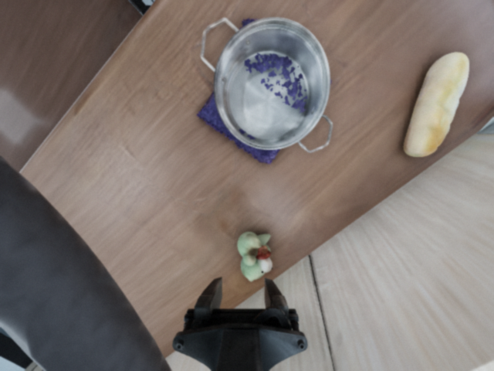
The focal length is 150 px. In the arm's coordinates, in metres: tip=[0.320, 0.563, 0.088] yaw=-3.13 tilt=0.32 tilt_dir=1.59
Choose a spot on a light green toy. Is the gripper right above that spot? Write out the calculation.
Light green toy: pixel (252, 260)
Where the gripper would land: (243, 270)
Offset right in the image ~ 0.011 m
Offset up in the image ~ 0.022 m
Image right, in the arm's axes = (cos(yaw), sin(yaw)) = (cos(-3.13), sin(-3.13)) = (-1.000, -0.012)
Image up, in the arm's axes = (-sin(yaw), cos(yaw)) = (0.012, -1.000)
Move = offset right * image right + offset up * image up = 0.011 * (-1.000, -0.012) + 0.022 * (0.012, -1.000) = (-0.011, -0.022) m
Goal = tip + move = (0.320, 0.563) + (-0.011, -0.022) = (0.309, 0.541) m
Length of the move = sqrt((-0.011)**2 + (-0.022)**2) = 0.025 m
Lined up (within 0.02 m)? 0.025 >= 0.02, so no
